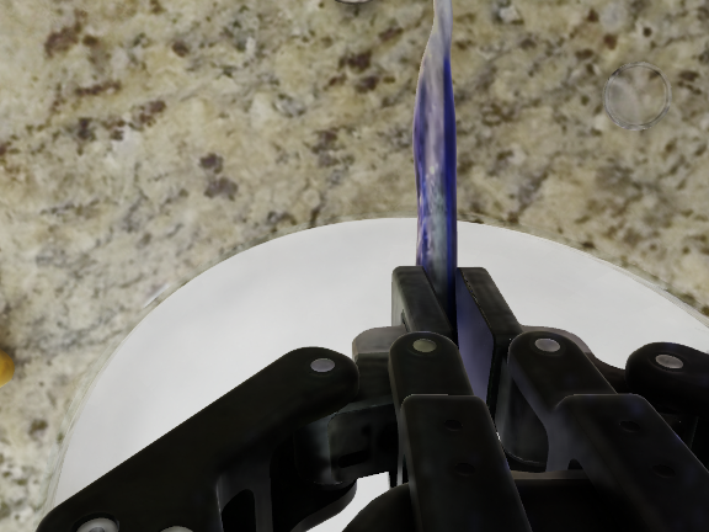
I'm about to grab the clear round disc. How wide is it? Answer: 0.03 m
From the camera, how far is the clear round disc? Answer: 0.28 m
